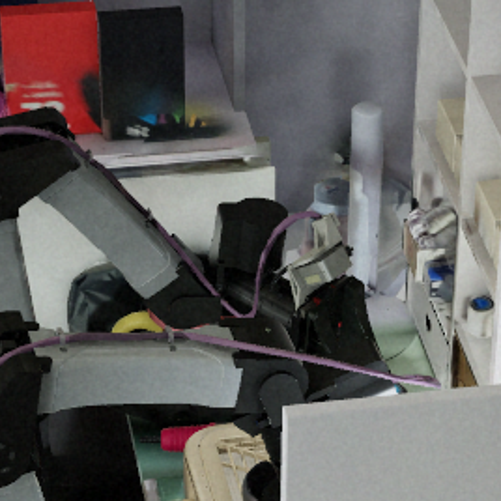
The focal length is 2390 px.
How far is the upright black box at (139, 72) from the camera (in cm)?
267.1
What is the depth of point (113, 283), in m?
2.79
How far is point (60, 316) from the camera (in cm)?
280.3
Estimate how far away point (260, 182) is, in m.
2.76
